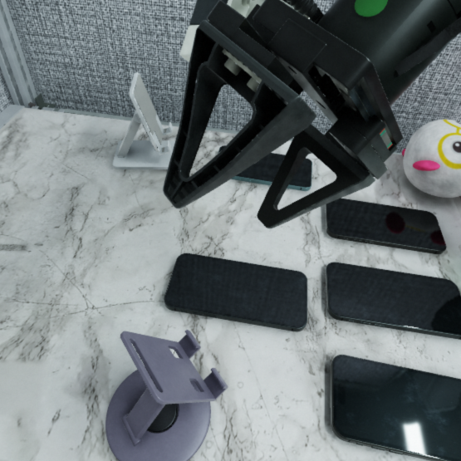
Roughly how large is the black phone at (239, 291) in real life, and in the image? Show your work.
True size ≈ 14.5 cm
Endpoints: (170, 279), (307, 303)
Size in pixels = sqrt((307 - 170)^2 + (303 - 279)^2) = 139 px
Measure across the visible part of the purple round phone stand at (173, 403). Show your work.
True size ≈ 8.3 cm
Endpoints: (114, 392), (210, 410)
Size in pixels = sqrt((210 - 114)^2 + (410 - 392)^2) = 98 px
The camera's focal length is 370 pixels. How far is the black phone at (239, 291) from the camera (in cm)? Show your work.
Depth = focal length * true size / size in pixels = 370 * 14.5 / 139 = 38.6 cm
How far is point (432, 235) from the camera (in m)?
0.468
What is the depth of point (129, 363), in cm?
34.0
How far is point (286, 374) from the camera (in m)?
0.342
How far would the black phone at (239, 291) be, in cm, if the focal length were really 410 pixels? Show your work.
Depth = focal length * true size / size in pixels = 410 * 14.5 / 139 = 42.8 cm
